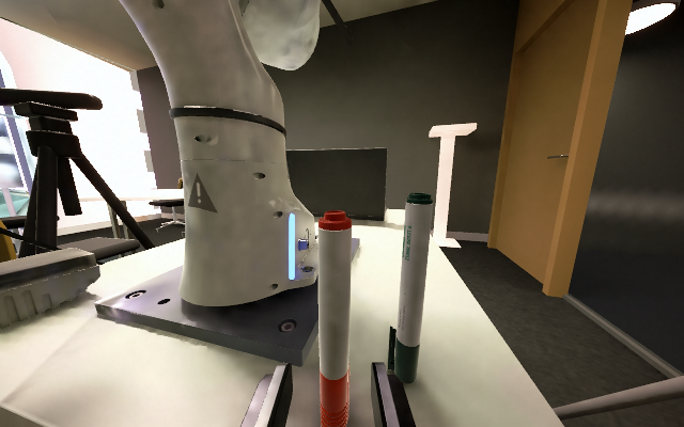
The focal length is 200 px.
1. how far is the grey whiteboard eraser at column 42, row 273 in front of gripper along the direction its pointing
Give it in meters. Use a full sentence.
The forward offset of the grey whiteboard eraser at column 42, row 273 from the gripper's fingertips along the approach axis is 0.112 m.
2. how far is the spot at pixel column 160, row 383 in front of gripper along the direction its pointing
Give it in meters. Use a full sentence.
The forward offset of the spot at pixel column 160, row 383 from the gripper's fingertips along the approach axis is 0.034 m.
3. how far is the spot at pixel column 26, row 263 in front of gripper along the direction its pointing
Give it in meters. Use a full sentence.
The forward offset of the spot at pixel column 26, row 263 from the gripper's fingertips along the approach axis is 0.120 m.
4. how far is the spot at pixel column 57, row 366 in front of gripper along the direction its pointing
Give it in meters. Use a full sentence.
The forward offset of the spot at pixel column 57, row 366 from the gripper's fingertips along the approach axis is 0.047 m.
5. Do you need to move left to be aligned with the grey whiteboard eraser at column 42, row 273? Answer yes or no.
Yes.
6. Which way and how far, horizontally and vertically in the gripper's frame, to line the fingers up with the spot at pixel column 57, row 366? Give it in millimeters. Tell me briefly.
You'd move 226 mm to the left and 52 mm down.
